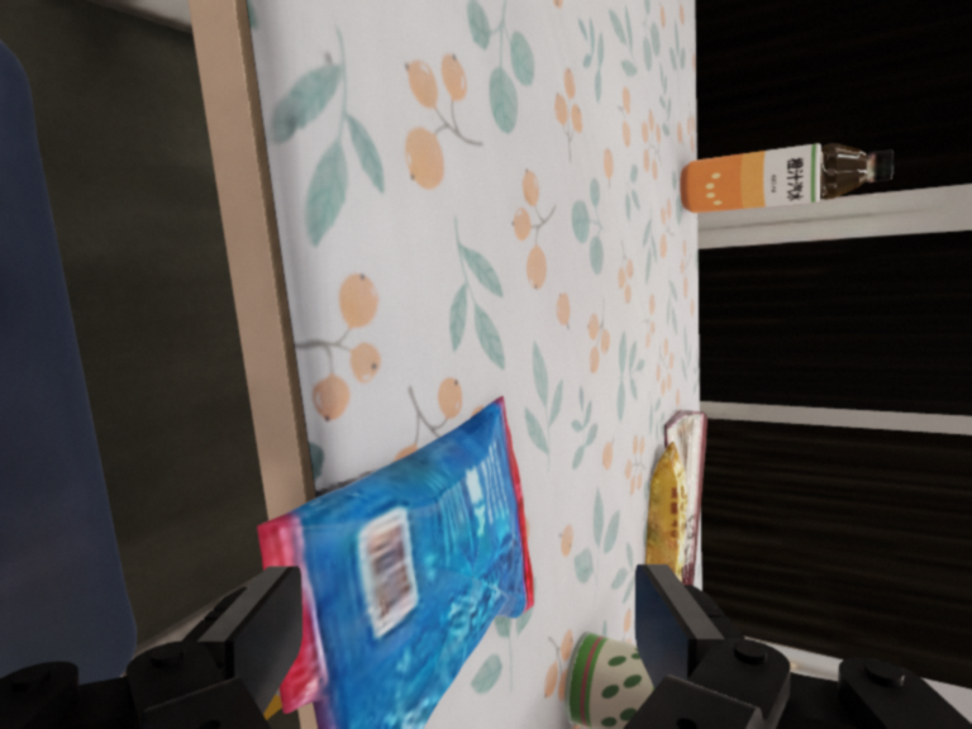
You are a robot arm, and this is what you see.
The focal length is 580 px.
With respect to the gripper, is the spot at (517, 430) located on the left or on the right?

right

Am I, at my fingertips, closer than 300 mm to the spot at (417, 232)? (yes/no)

Yes.

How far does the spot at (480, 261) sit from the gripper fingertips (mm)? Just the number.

199

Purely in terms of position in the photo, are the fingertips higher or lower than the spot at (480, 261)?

Lower.

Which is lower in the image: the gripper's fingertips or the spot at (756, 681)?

The spot at (756, 681).

